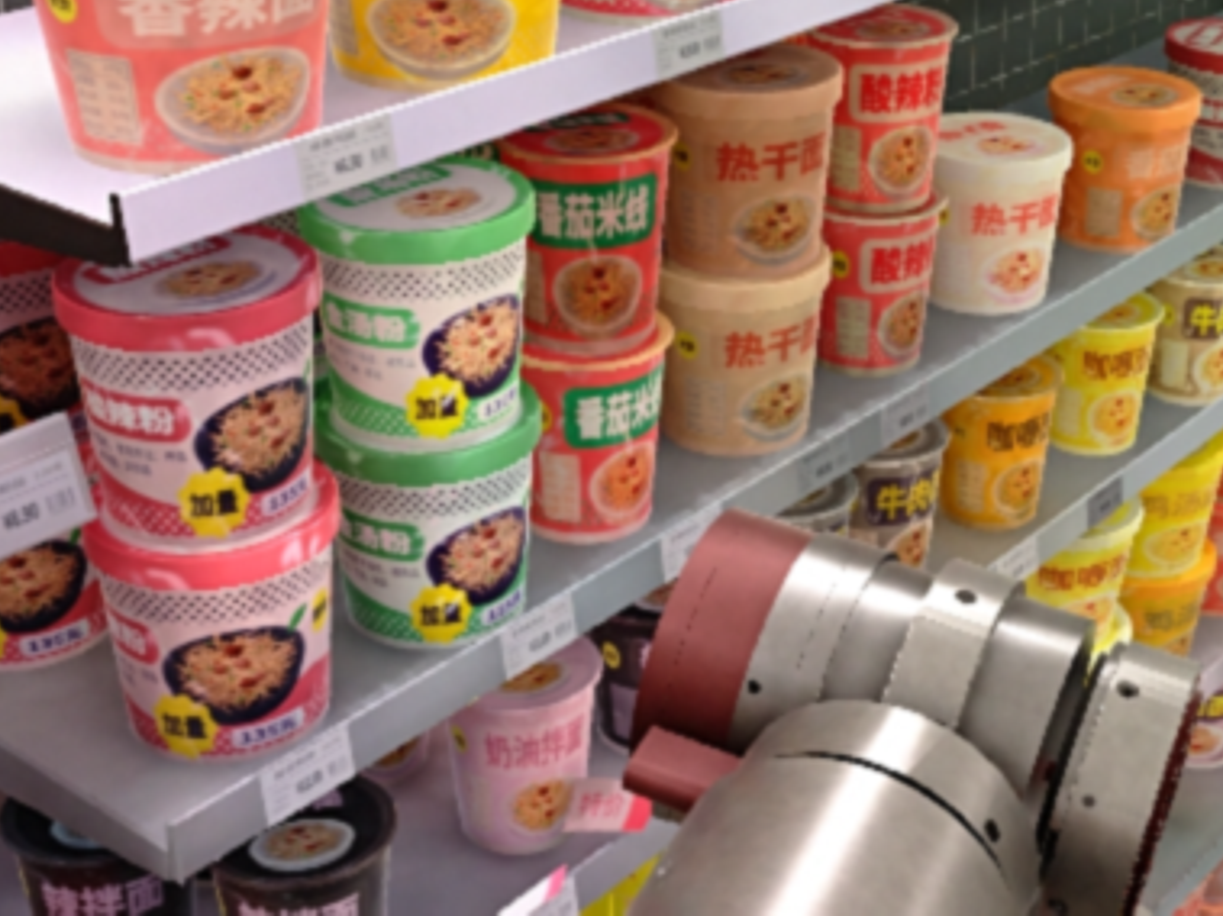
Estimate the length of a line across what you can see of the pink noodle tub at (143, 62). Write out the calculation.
Real span ≈ 11.4 cm
Edge pixels: (35, 9), (329, 9)
Span in the image = 329 − 35 = 294 px
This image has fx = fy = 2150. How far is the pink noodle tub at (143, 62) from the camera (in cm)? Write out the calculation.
Depth = focal length × real span / span in the image = 2150 × 11.4 / 294 = 83.4 cm
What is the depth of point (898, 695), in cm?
62.4
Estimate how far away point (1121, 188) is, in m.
1.562
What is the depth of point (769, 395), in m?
1.260
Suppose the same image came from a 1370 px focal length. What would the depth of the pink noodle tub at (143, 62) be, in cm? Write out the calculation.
Depth = focal length × real span / span in the image = 1370 × 11.4 / 294 = 53.1 cm
